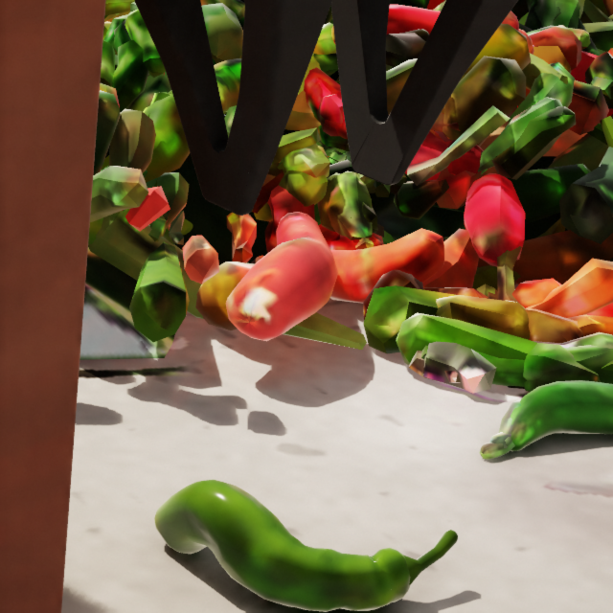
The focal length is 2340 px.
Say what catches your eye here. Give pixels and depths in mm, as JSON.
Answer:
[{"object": "loose red pepper", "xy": [307, 281], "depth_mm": 731}, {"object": "green pepper", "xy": [543, 406], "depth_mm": 708}]

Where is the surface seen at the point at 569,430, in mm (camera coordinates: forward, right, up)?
(718, 81, -38)

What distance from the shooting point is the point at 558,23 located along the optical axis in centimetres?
91.5

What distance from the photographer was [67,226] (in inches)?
19.85

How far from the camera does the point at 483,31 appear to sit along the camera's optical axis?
56.1cm

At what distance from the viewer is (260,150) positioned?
1.762 feet

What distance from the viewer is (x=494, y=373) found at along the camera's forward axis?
74.2cm

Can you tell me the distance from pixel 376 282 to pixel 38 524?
27.5 centimetres

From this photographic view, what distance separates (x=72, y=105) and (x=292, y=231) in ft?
0.973

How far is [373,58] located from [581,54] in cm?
31.3

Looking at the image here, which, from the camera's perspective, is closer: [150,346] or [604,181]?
[150,346]

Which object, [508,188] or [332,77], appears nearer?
[508,188]

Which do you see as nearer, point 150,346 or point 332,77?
point 150,346

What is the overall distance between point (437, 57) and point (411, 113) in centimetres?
1.6

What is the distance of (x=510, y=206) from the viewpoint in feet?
2.644

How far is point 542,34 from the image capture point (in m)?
0.874

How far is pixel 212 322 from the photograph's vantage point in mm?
765

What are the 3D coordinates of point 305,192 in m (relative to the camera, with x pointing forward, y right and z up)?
(0.805, 0.000, 0.039)
